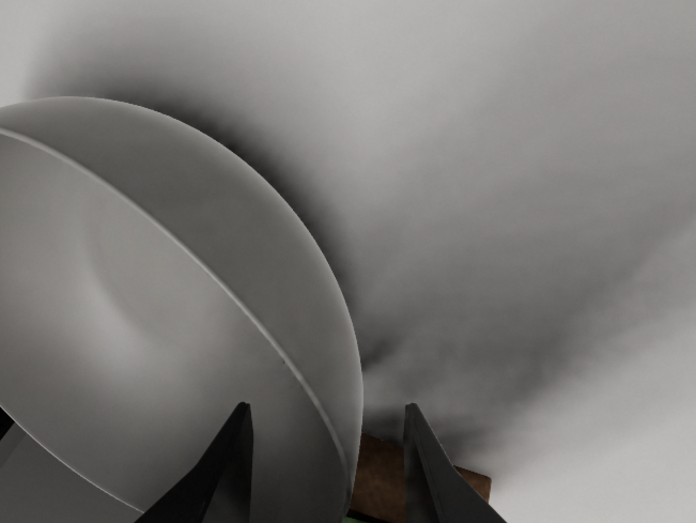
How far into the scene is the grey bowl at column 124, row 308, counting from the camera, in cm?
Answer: about 19.2 centimeters
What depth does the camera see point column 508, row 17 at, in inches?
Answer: about 3.8 inches
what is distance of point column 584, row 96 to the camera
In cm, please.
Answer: about 10.1 centimeters
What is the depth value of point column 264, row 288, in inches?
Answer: about 3.2 inches
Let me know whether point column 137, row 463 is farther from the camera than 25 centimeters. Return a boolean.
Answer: false
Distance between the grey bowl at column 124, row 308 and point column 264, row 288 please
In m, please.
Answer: about 0.140 meters
